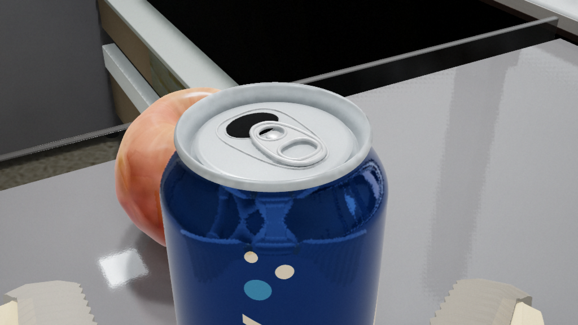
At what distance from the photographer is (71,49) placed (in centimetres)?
182.3

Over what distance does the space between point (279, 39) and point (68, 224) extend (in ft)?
2.512

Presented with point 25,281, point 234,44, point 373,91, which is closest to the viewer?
point 25,281

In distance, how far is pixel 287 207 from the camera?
16.0cm

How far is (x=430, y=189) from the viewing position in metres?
0.362

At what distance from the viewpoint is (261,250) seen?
0.161 m

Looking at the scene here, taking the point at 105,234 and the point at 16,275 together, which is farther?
the point at 105,234

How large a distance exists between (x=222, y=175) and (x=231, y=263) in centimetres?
2.3

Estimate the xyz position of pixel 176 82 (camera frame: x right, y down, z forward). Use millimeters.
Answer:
(-232, -166, 1344)

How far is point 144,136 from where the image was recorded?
0.929 ft

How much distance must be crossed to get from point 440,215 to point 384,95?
0.137 meters

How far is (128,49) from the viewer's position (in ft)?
5.368

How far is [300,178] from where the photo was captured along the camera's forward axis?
0.157m

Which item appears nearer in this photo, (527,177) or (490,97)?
(527,177)

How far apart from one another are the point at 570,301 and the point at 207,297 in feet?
0.622

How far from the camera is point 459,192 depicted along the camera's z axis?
0.360 meters

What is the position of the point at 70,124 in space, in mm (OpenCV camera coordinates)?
(-650, -113, 1932)
